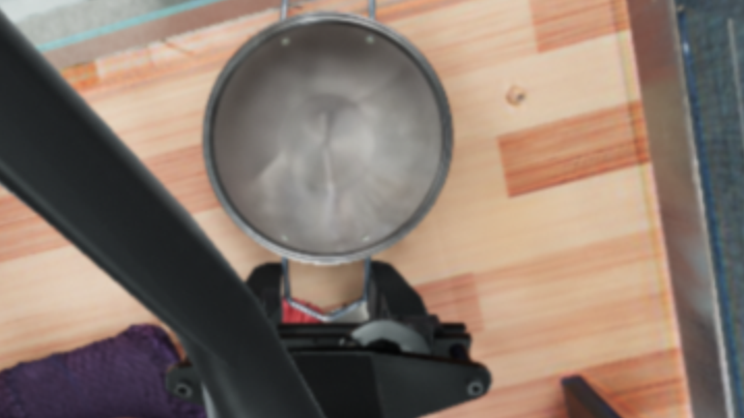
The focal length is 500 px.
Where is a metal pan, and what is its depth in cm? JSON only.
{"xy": [305, 166], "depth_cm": 23.0}
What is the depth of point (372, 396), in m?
0.135
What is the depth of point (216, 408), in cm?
3.6
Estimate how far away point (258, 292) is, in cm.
18.7
